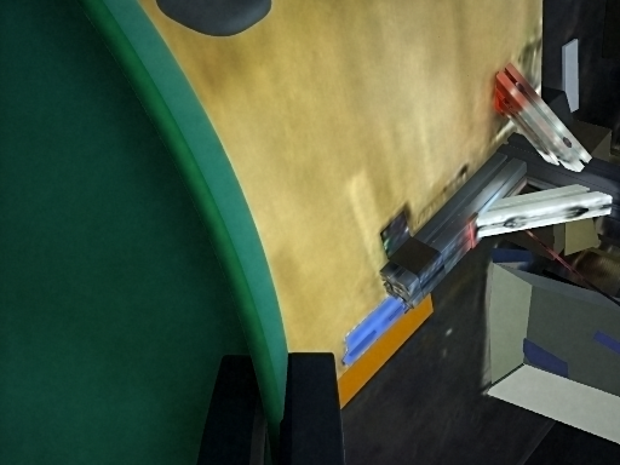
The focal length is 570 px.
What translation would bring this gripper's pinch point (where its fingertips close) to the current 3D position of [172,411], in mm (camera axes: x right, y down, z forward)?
(-19, 4, 15)

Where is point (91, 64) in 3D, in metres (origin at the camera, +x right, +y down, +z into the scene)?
(-0.028, -0.021, 0.072)

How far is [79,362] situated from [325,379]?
0.166 ft

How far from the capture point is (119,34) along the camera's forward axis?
5.0 centimetres

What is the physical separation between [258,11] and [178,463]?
0.196 meters

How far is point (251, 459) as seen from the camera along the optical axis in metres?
0.056

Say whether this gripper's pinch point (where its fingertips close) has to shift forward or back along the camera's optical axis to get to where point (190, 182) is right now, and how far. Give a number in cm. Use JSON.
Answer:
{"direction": "back", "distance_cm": 2.6}

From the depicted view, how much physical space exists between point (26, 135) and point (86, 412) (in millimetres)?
50

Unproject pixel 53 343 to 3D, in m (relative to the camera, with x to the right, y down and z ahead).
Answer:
(-0.044, 0.019, 0.097)

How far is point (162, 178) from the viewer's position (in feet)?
0.247

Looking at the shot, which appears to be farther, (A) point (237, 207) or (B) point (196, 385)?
(B) point (196, 385)

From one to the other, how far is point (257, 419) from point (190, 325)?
27 mm

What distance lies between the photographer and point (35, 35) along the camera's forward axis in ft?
0.242

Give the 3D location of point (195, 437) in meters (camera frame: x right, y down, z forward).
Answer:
(-0.019, 0.034, 0.094)

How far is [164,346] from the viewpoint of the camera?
8.8 cm

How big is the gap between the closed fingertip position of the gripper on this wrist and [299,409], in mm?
17

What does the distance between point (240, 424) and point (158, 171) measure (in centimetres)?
3.5

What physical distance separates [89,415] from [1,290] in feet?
0.088

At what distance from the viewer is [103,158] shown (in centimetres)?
7.8

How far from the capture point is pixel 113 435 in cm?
10.1

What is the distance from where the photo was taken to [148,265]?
8.2 centimetres

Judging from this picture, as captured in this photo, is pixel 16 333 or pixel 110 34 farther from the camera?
pixel 16 333

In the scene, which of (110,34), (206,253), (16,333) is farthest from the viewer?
(16,333)

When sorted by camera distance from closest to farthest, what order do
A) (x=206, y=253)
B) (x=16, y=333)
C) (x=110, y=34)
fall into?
(x=110, y=34)
(x=206, y=253)
(x=16, y=333)

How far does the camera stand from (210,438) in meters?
0.058
